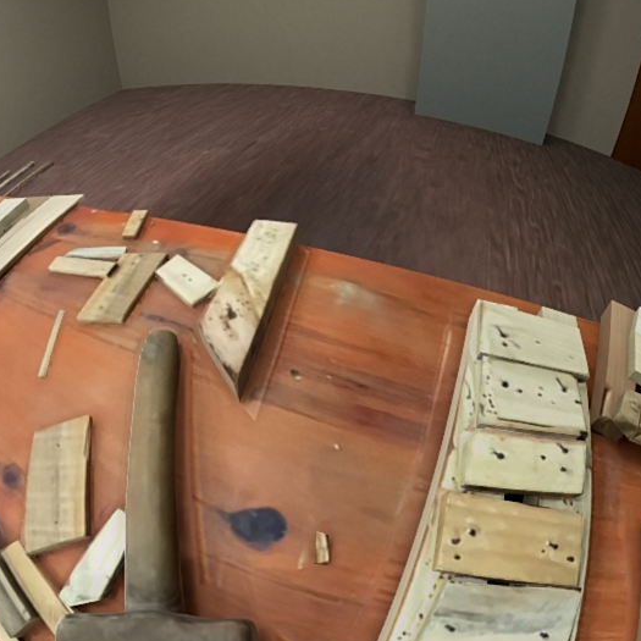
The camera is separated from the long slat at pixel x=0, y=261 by 0.388 m.
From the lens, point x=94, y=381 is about 0.288 m away.
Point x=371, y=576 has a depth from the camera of 0.198 m.
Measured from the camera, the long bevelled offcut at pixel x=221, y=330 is 0.295 m away.
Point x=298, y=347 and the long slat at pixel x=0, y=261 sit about 0.433 m from each other.
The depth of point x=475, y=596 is 0.161 m.
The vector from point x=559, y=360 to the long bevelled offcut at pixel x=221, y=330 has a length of 0.273 m.
